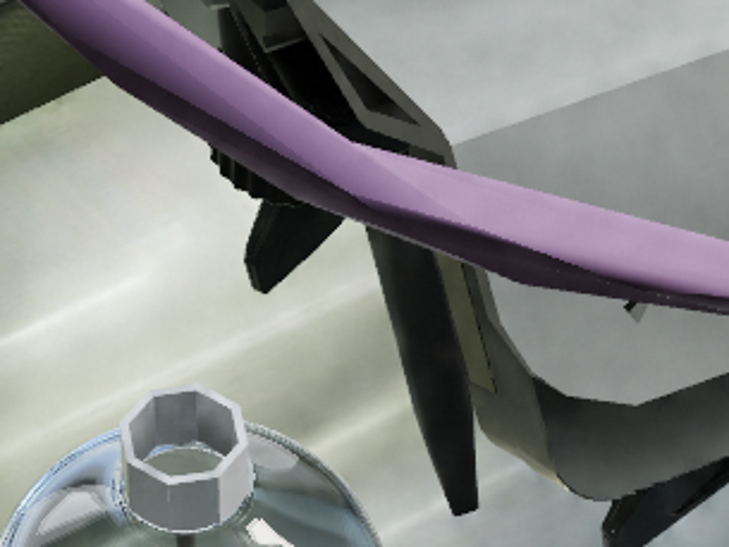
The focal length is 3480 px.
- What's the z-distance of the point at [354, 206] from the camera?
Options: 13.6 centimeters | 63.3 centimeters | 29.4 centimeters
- 29.4 centimeters
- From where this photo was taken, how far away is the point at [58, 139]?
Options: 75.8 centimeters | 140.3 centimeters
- 75.8 centimeters
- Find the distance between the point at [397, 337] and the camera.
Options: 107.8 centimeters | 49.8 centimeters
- 49.8 centimeters
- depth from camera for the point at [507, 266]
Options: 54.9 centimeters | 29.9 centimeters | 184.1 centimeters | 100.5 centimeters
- 29.9 centimeters
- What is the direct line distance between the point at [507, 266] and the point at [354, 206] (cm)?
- 1.5 centimeters.
